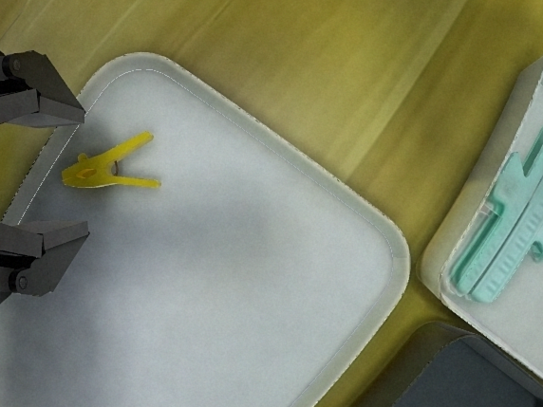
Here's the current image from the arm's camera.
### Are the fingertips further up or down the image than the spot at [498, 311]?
up

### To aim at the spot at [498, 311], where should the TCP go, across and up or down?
258 mm to the right and 98 mm down

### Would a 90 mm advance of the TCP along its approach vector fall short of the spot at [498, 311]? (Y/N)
N

